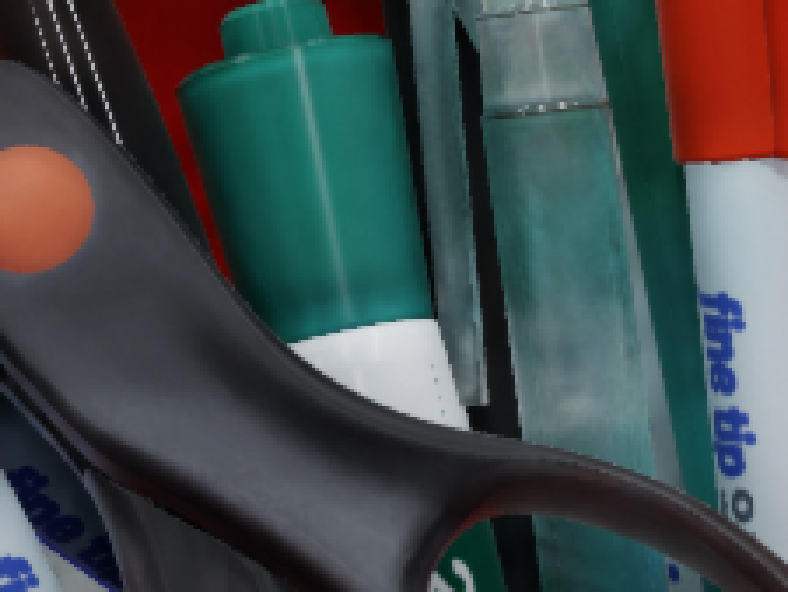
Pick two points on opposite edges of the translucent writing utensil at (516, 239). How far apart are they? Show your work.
Real span ~ 1.6 cm
Opposite edges: (431, 251), (623, 226)
Span in the image = sqrt((623 - 431)**2 + (251 - 226)**2) = 194 px
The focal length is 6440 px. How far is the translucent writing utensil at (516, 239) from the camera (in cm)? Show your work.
Distance = focal length * real span / span in the image = 6440 * 1.6 / 194 = 53.1 cm
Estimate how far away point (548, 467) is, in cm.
50.8
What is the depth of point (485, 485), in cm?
50.8
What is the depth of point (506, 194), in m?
0.529
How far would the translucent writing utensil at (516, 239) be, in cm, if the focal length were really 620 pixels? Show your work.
Distance = focal length * real span / span in the image = 620 * 1.6 / 194 = 5.1 cm
